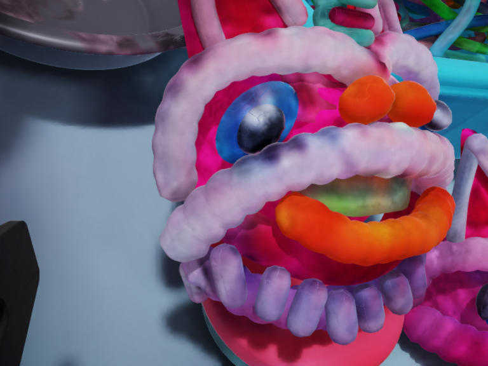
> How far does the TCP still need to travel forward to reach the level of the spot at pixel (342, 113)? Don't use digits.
four centimetres
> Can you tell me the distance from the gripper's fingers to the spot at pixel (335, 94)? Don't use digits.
six centimetres
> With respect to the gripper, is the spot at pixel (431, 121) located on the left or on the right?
right
